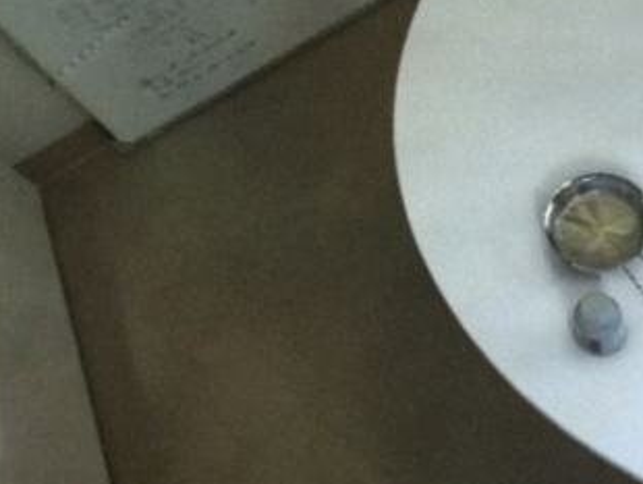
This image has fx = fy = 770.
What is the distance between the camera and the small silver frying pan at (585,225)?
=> 0.728m
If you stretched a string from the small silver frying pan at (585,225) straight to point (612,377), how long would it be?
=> 0.149m
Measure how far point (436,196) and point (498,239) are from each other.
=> 0.085m
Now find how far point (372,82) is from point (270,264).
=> 0.503m
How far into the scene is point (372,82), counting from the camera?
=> 1.819m
